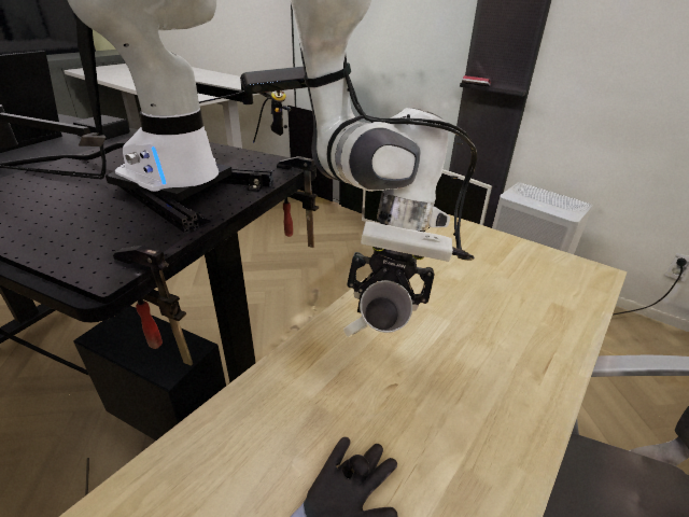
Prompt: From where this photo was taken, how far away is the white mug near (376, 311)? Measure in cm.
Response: 78.3 cm

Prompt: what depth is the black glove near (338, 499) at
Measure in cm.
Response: 56.7 cm

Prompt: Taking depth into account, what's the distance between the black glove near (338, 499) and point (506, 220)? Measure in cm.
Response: 160.7 cm

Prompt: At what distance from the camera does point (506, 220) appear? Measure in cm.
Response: 189.6 cm

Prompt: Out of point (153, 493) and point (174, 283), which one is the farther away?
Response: point (174, 283)

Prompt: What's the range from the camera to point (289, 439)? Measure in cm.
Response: 65.5 cm

